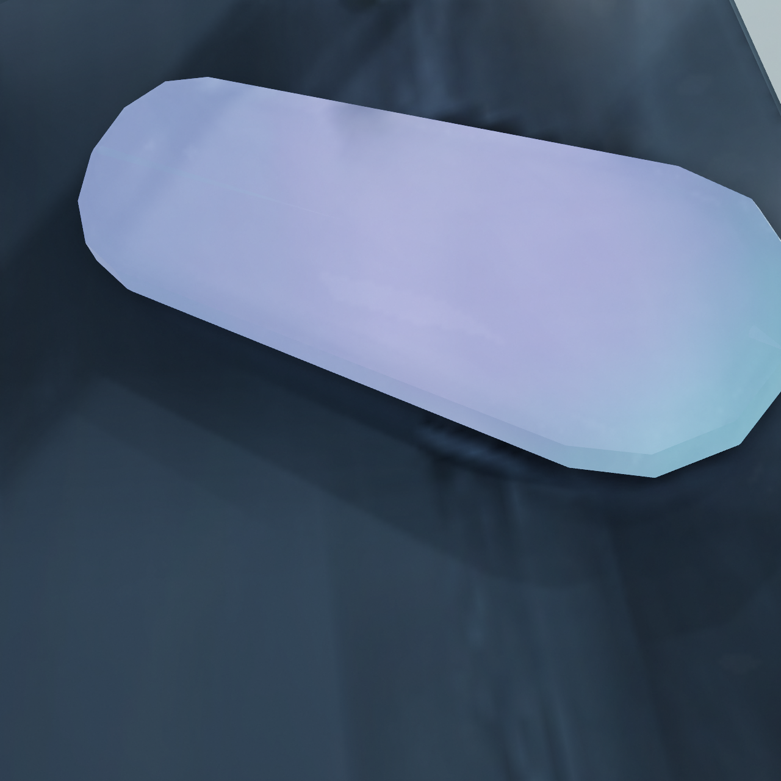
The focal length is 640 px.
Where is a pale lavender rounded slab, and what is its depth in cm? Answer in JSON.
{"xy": [323, 245], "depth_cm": 16.8}
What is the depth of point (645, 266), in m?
0.138
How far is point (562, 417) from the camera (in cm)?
13.7
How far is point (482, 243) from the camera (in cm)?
15.2
